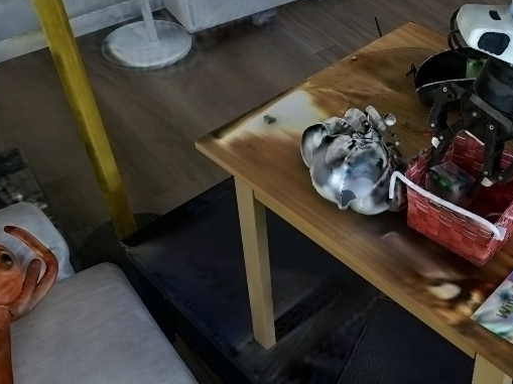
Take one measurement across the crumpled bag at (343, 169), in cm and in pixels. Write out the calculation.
Actual size: about 12.4 cm
Edges: (312, 180), (400, 151)
Size in the image = sqrt((400 - 312)^2 + (180 - 151)^2) = 93 px
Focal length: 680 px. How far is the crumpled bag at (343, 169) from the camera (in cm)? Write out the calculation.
Depth = focal length * actual size / size in the image = 680 * 12.4 / 93 = 90.7 cm
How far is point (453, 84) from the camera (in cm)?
81.7
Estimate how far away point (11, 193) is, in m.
2.324
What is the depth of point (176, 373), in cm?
136.6
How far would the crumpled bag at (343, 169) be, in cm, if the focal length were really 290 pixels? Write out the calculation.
Depth = focal length * actual size / size in the image = 290 * 12.4 / 93 = 38.7 cm
